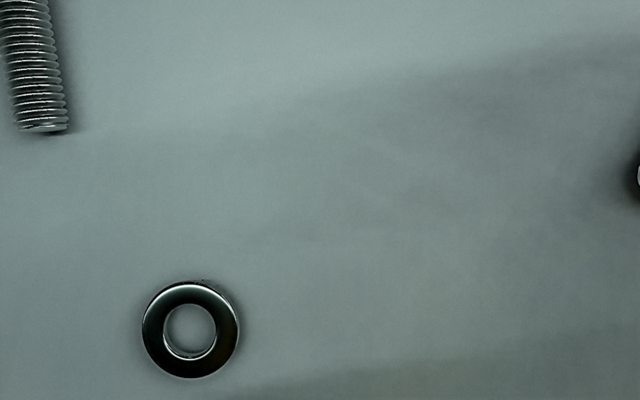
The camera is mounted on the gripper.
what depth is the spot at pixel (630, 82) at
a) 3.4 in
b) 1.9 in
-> a) 3.4 in
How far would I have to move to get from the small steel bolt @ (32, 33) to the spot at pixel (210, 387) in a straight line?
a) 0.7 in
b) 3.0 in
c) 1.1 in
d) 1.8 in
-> b) 3.0 in
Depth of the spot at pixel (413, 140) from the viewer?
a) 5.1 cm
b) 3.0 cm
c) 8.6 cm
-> c) 8.6 cm
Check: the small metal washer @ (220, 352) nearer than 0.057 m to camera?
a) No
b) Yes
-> a) No
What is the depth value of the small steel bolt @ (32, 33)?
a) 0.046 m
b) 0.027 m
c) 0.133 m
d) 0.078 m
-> d) 0.078 m
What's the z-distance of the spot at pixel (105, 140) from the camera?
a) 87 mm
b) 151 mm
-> a) 87 mm
